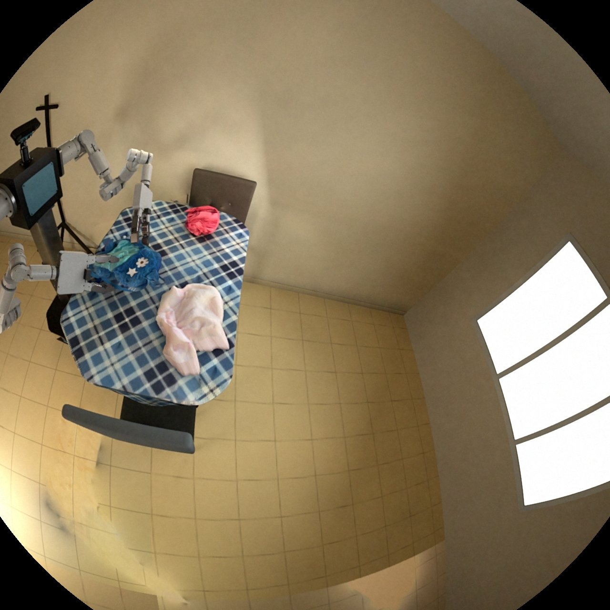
Measured from the camera, the coral pink crumpled garment at pixel [206, 219] is 136.0cm away.
The estimated depth of pixel [157, 106] from the camera is 104.2cm.
The distance from the camera to pixel [335, 250] exceeds that to pixel [232, 96] by 107.7cm.
